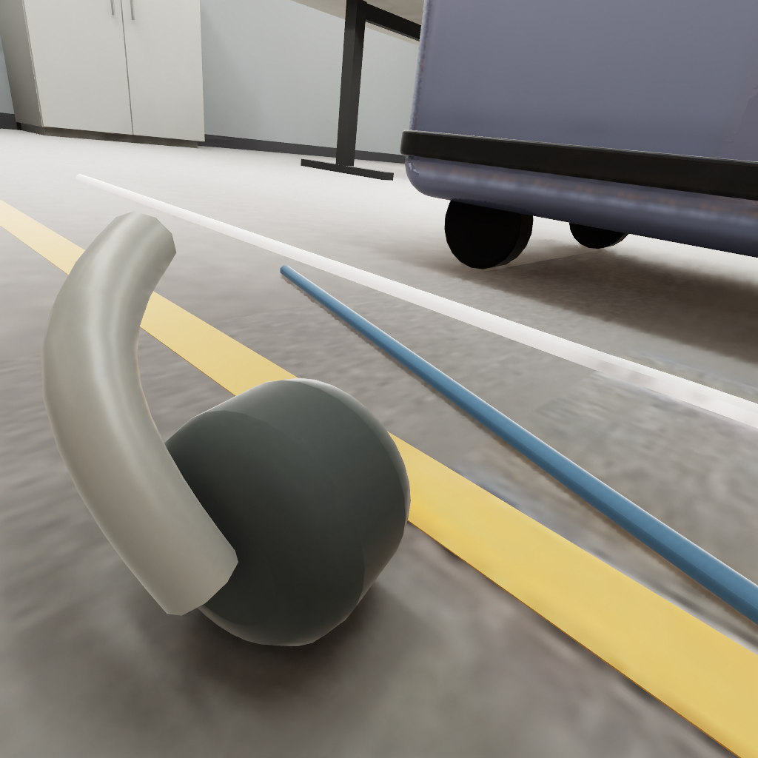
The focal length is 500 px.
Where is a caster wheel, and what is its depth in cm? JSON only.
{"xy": [291, 526], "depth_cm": 11.9}
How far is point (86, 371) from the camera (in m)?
0.11
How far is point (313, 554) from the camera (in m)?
0.12
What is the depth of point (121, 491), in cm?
10.5
